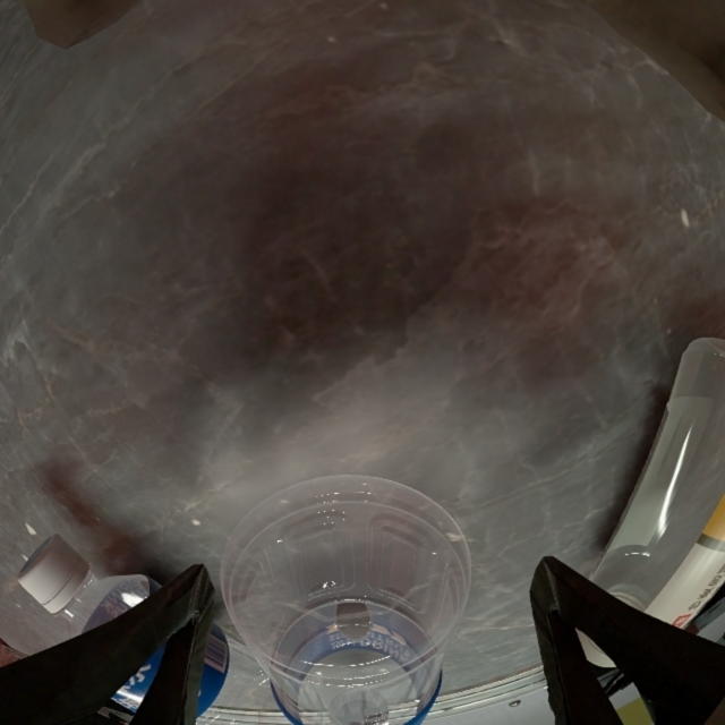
### As seen in the photo, which lies farther from the camera: the point at (289, 105) or the point at (0, 497)?
point at (0, 497)

### does the point at (552, 338) sit closer to the lens than the point at (519, 687) does
Yes

### What is the depth value of the point at (593, 476) in meters? Digits only.
0.111

### camera to the point at (99, 431) distance pls
Use meters. Digits only.
0.101

### Distance, the point at (0, 497) to the point at (519, 687) in meters? Digits only.
0.383

